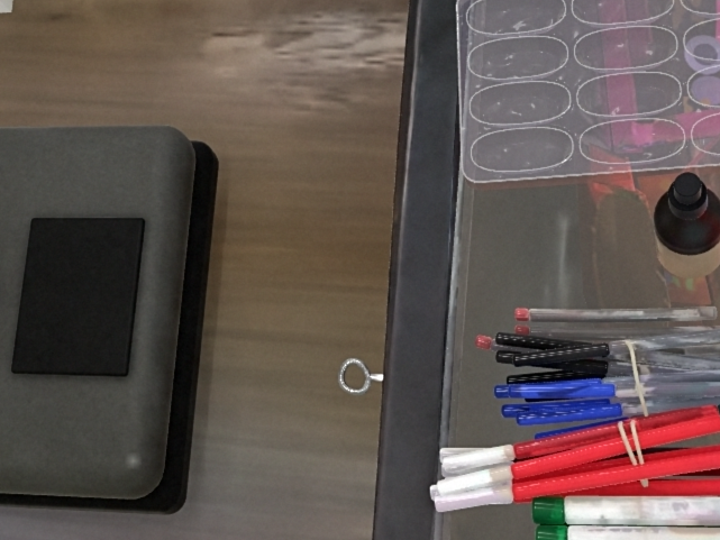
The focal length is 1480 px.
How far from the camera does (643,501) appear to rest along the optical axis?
76.0 centimetres

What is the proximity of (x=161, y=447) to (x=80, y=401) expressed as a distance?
0.111m

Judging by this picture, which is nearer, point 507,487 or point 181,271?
point 507,487

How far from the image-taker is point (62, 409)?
5.754 feet

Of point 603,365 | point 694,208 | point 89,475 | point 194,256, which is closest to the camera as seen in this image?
point 694,208

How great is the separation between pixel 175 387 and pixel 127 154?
298 mm

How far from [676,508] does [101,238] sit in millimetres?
1162

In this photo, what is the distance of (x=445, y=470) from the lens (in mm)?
799

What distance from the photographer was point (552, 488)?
0.766 metres

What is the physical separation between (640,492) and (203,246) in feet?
3.909

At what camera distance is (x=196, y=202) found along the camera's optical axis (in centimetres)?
189.9

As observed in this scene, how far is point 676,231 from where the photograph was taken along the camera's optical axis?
2.492 ft

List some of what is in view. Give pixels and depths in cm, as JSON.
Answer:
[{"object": "clear plastic tray", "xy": [541, 100], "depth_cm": 86.0}]

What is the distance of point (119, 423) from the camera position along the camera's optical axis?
1.735m

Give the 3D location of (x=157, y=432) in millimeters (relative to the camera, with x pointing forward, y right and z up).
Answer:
(1752, -241, -194)

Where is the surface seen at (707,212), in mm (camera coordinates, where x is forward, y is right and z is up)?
(754, 175, 29)

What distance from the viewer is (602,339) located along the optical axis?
0.810 meters

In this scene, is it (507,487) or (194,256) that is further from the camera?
(194,256)
